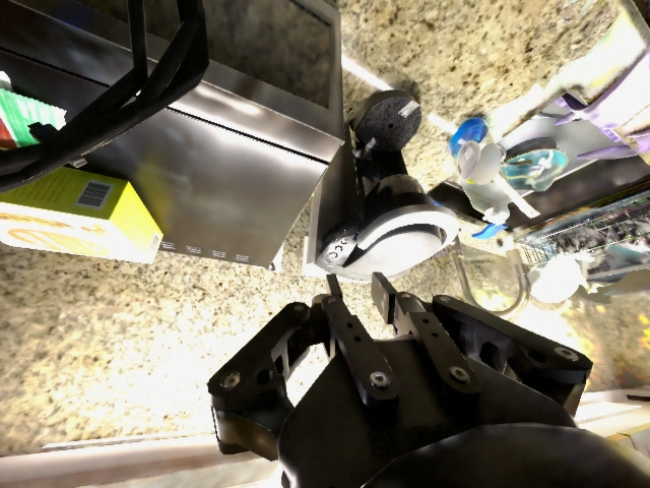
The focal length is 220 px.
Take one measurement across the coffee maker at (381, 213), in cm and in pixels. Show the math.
Real span ~ 26.0 cm
Opposite edges: (321, 189), (449, 242)
Apparent span = sqrt((449 - 321)**2 + (242 - 189)**2) = 139 px
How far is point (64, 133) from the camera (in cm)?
6.8
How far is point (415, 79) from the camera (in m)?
0.406
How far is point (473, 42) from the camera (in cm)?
35.6
